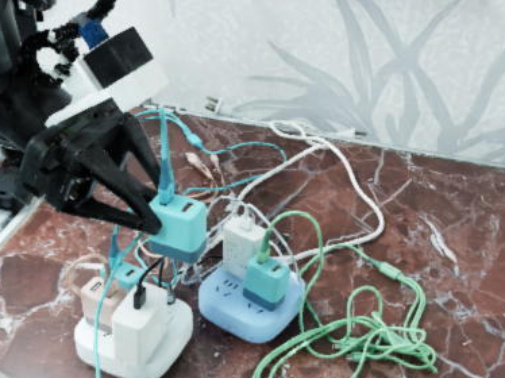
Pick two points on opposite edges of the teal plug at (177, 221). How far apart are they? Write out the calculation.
Actual size ~ 3.4 cm
Opposite edges: (161, 221), (206, 221)
Apparent size = 206 - 161 = 45 px
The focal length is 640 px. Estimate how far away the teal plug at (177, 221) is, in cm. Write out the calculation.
Distance = focal length * actual size / apparent size = 640 * 3.4 / 45 = 48.4 cm
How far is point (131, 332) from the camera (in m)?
0.564
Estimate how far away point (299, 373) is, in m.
0.646
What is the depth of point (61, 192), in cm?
48.0
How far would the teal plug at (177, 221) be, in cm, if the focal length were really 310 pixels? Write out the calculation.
Distance = focal length * actual size / apparent size = 310 * 3.4 / 45 = 23.4 cm
